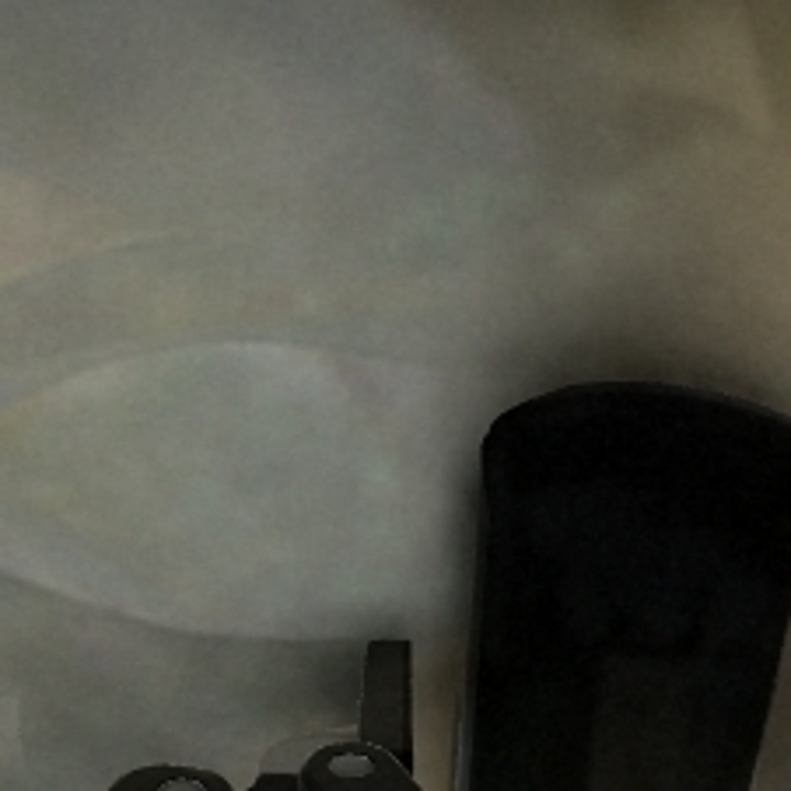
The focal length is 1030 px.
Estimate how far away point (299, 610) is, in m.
0.148
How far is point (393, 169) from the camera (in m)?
0.132
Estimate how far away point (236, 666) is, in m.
0.149
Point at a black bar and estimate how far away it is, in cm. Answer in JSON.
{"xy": [603, 614], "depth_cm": 15.2}
